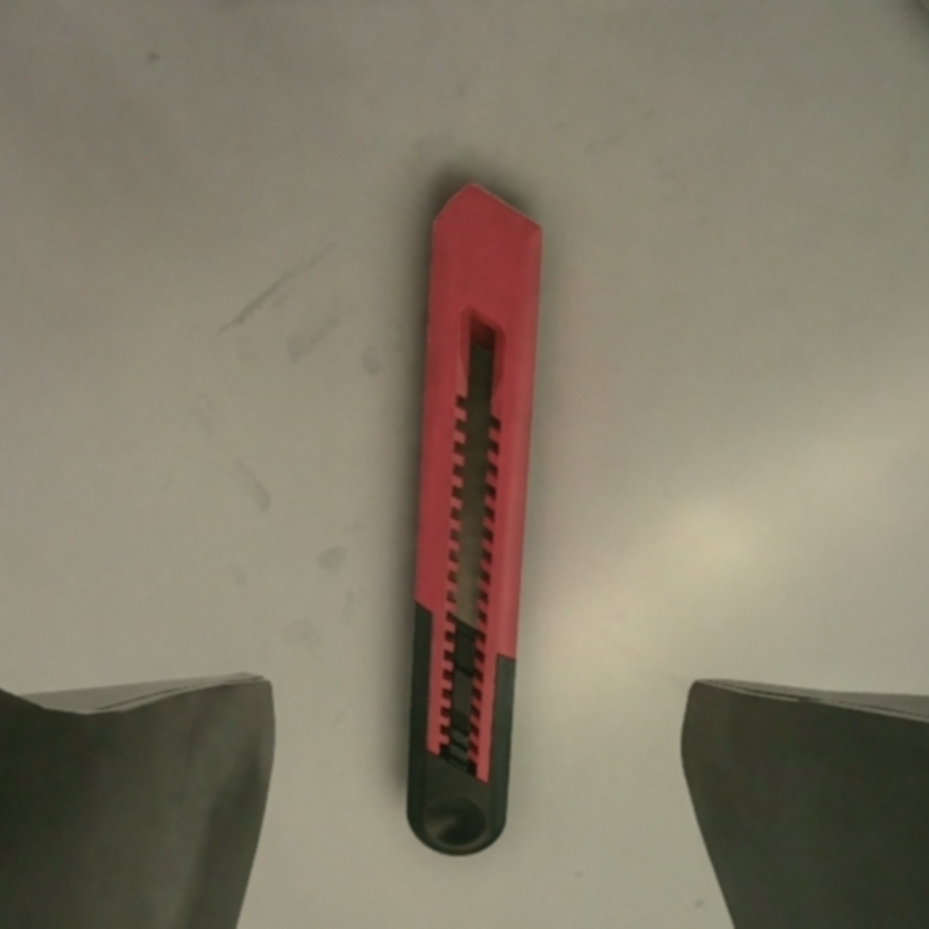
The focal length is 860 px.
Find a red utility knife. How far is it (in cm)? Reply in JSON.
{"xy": [481, 239], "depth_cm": 16.8}
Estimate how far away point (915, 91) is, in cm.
16.9
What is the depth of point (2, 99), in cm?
17.3
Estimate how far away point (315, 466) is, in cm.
19.7
